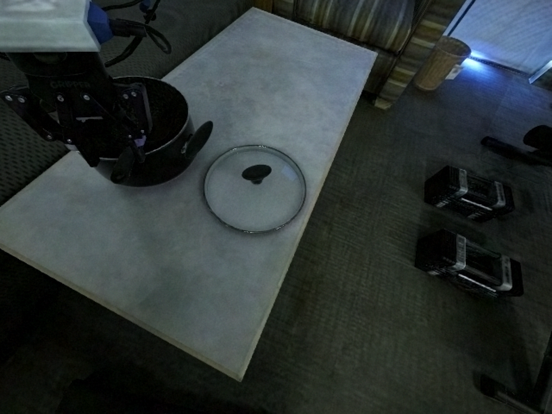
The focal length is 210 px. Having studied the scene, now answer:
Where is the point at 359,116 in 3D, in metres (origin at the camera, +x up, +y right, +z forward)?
(0.578, 0.528, 1.321)

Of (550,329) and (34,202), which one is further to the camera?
(550,329)

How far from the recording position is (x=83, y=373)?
2.099 feet

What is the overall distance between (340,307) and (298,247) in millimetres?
279

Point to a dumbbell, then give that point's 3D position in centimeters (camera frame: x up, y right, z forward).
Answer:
[454,185], at (9.6, 80.5, 94.0)

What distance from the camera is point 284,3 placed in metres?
1.08

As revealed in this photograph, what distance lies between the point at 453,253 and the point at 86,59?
109.2 centimetres

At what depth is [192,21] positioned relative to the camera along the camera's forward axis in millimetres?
796

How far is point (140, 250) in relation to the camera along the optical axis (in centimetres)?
39.8

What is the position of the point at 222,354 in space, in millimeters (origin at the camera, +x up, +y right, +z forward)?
(-242, -87, 342)

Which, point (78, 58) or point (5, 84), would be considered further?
point (5, 84)

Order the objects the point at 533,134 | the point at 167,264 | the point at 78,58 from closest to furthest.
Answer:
the point at 78,58, the point at 167,264, the point at 533,134

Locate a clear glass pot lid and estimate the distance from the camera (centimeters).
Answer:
(267,179), 45.9 centimeters

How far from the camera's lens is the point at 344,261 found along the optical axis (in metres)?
0.89

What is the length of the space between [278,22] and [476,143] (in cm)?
140.9

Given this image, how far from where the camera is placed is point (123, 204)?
1.424ft

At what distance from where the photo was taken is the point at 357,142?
121.4 centimetres

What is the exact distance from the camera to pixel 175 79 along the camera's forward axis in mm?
621

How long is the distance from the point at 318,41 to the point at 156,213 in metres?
0.86
